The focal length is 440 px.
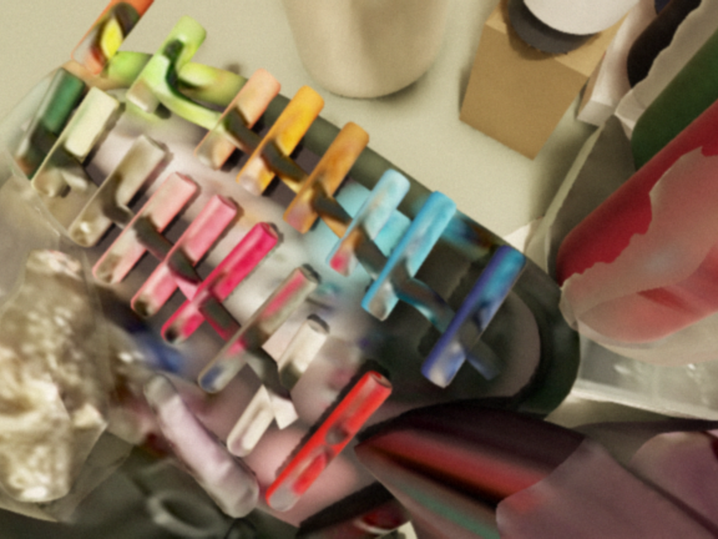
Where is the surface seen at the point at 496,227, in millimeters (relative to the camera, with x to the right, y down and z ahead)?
(66, -20, 205)

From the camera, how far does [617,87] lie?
0.640 feet

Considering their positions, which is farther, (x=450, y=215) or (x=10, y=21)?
(x=10, y=21)

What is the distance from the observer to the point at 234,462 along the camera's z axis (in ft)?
0.564

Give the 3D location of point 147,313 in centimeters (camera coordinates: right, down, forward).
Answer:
(-8.5, 1.8, 18.1)

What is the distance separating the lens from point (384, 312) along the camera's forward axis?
14.9cm

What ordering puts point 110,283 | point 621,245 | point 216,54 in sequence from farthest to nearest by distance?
1. point 216,54
2. point 110,283
3. point 621,245

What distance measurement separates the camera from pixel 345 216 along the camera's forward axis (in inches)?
6.12

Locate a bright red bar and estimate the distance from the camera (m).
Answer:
(289,487), 0.155 m

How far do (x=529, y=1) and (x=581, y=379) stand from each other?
5.03 inches

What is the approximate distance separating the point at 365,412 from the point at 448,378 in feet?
0.104

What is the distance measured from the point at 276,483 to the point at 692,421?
0.511 ft

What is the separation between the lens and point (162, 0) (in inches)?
9.78

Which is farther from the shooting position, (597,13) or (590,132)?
(590,132)

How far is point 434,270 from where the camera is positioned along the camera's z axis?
0.555 feet

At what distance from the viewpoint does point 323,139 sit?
0.164 meters

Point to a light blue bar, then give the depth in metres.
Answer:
[377,301], 0.148 metres

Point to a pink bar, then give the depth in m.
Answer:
(151, 291), 0.177 m

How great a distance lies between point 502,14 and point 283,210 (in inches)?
4.30

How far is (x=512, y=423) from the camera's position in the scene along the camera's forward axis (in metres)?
0.145
